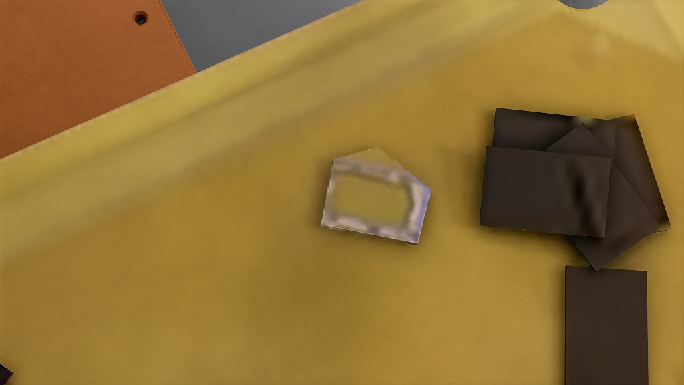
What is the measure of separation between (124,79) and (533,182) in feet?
1.840

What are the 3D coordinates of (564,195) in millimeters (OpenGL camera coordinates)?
(64, -1, -303)

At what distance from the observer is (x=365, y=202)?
0.994 ft

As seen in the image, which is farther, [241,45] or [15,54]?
[241,45]

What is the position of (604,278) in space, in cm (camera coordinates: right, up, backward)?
(7.6, -2.5, -30.5)

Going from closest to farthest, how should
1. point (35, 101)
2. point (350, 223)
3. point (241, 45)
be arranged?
point (350, 223), point (35, 101), point (241, 45)

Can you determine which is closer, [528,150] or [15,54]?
[528,150]

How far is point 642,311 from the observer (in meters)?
0.304

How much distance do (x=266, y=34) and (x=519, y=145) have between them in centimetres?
87.5

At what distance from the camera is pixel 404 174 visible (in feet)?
1.005

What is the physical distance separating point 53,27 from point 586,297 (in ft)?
2.005

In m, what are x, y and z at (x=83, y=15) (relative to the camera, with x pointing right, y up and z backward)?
(-0.201, 0.138, -0.820)

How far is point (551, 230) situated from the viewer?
11.89 inches

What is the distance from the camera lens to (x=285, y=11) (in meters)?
1.169

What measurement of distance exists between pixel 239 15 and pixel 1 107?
415 millimetres

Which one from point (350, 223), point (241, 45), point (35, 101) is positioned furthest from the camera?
point (241, 45)

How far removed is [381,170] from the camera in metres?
0.306

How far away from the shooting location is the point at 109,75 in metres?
0.811

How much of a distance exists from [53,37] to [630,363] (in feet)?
2.035

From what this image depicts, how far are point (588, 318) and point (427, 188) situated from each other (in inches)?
2.33

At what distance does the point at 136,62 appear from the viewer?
2.675 ft

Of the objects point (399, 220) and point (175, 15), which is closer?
point (399, 220)

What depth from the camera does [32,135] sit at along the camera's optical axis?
794 mm
